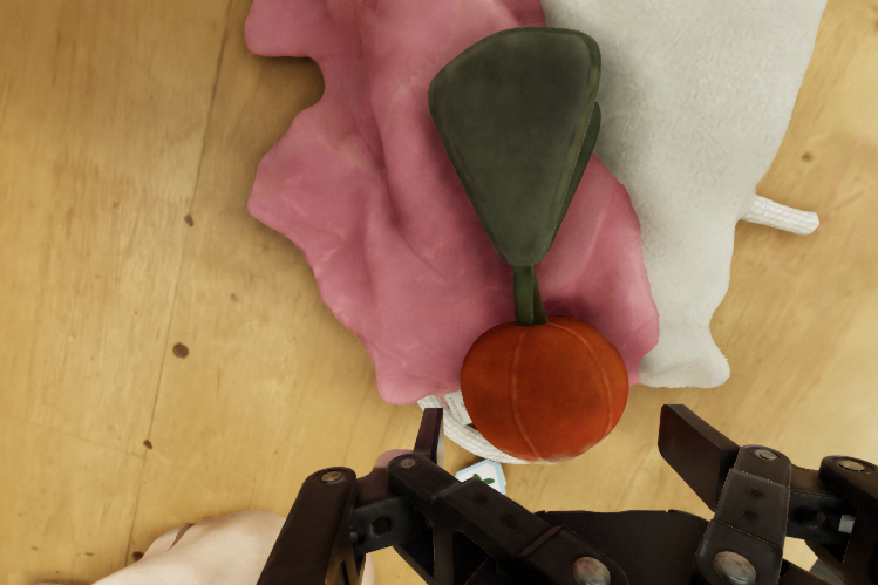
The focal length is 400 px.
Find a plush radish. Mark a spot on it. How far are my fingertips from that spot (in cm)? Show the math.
Where the fingertips would meet: pixel (546, 415), depth ≈ 17.0 cm
Plush radish: pixel (531, 371), depth ≈ 17.2 cm
Forward = object depth − fingertip depth = 17.2 − 17.0 = 0.2 cm
Right of the fingertips ≈ -0.5 cm
Down from the fingertips ≈ -1.8 cm
Straight-line distance = √(forward² + right² + down²) = √(0.2² + (-0.5)² + (-1.8)²) = 1.9 cm
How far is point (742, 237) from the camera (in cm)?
22.5
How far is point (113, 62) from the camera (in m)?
0.20
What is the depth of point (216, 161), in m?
0.21
